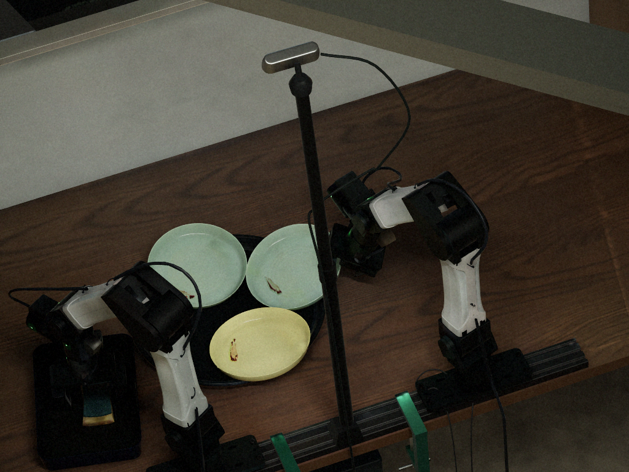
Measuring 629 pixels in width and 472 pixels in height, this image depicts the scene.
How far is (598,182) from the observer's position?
183.43 inches

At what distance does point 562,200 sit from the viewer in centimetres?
463.6

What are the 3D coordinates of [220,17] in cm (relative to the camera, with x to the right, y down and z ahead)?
(-17.6, -40.8, 458.0)

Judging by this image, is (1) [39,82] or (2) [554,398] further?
(2) [554,398]

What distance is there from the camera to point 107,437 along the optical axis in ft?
14.212

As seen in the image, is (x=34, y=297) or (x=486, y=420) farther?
(x=486, y=420)

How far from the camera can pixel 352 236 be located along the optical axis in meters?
4.366

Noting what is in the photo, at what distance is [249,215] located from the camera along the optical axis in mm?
4673

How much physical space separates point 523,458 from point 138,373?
107.0cm

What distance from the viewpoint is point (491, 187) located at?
4672mm

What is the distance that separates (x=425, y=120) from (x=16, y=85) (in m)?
0.820

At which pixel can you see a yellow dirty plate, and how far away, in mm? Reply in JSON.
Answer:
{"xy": [287, 338], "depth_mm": 4434}

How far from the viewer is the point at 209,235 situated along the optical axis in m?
4.607

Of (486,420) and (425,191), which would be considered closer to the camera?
(425,191)

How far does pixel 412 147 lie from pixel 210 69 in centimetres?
42.5

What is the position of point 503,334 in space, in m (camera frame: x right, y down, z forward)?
(0.343, 0.178, 4.427)

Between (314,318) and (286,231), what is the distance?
0.636 ft

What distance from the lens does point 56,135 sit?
15.249 feet
